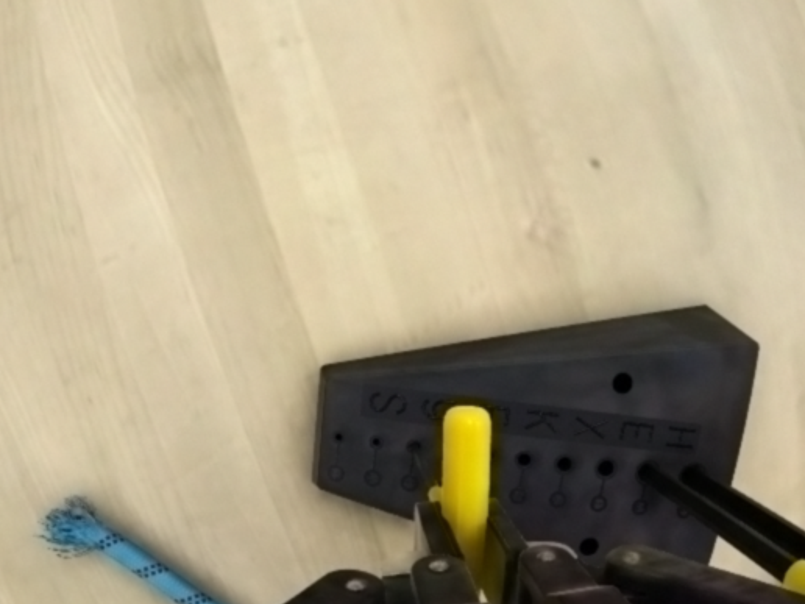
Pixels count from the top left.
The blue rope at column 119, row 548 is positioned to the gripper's left.
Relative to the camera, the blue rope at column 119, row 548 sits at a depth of 10.1 in.
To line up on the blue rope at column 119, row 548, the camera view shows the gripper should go down.
